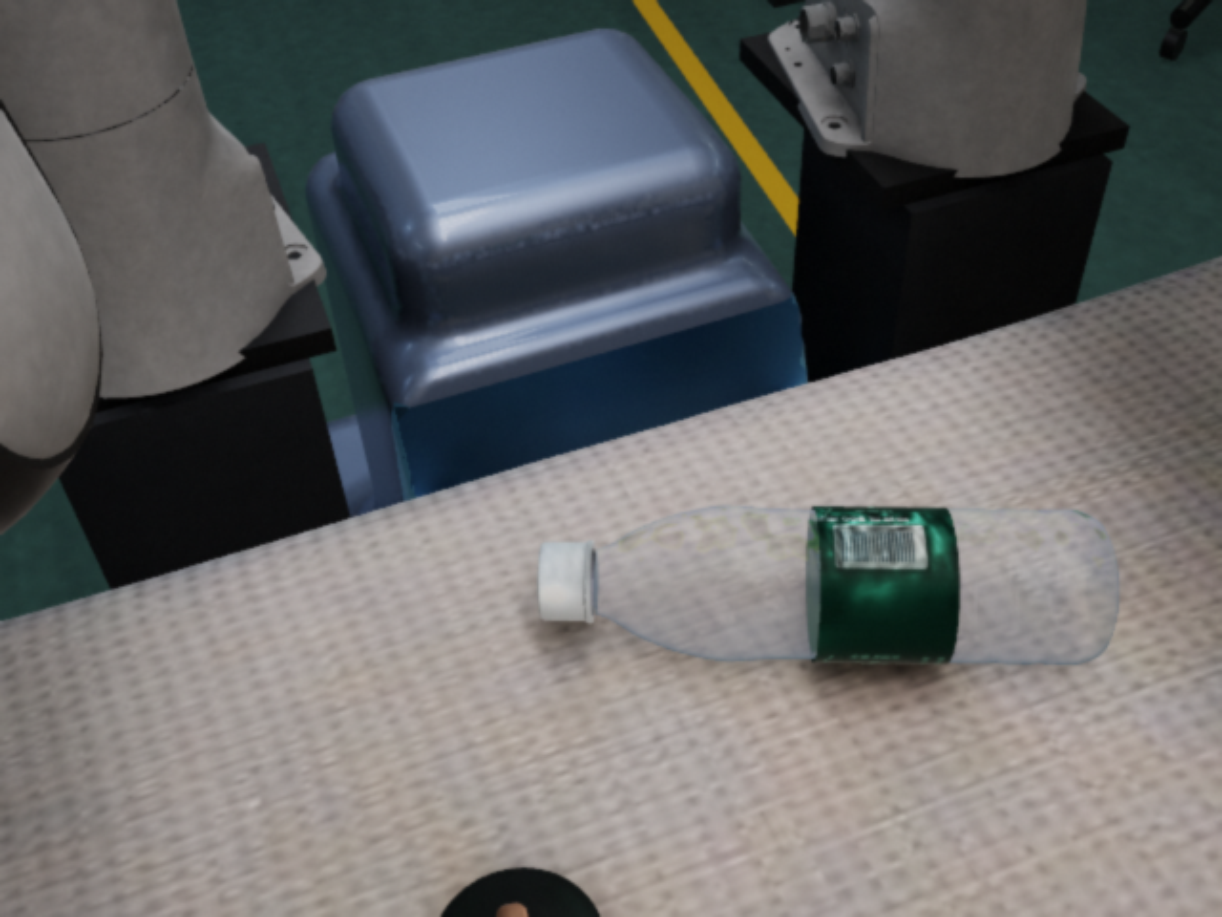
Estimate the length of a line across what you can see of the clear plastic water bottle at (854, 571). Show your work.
Actual span ~ 6.2 cm
Opposite edges: (854, 506), (854, 662)
Span in pixels = 662 - 506 = 156 px
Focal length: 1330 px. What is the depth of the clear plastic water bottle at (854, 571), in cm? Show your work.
Distance from the camera = focal length * actual span / span in pixels = 1330 * 6.2 / 156 = 52.9 cm
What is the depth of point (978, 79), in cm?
76.1
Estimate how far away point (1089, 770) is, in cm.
51.3
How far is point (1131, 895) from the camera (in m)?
0.476
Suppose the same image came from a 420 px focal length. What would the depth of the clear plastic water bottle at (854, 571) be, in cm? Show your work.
Distance from the camera = focal length * actual span / span in pixels = 420 * 6.2 / 156 = 16.7 cm
